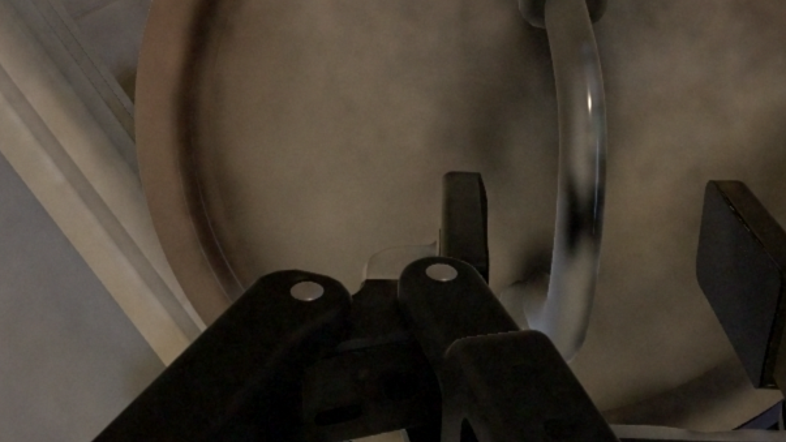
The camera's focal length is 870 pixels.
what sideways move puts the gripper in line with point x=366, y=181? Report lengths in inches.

1.8 inches to the left.

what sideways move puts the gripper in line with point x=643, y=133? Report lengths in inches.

0.7 inches to the right.

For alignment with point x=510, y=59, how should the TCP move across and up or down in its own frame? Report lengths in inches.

0.5 inches to the left, then 1.0 inches up.

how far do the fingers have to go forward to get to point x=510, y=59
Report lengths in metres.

Approx. 0.031 metres.

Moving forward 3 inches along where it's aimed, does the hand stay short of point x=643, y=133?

no

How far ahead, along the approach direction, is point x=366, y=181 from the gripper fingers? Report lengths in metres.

Approximately 0.032 metres.

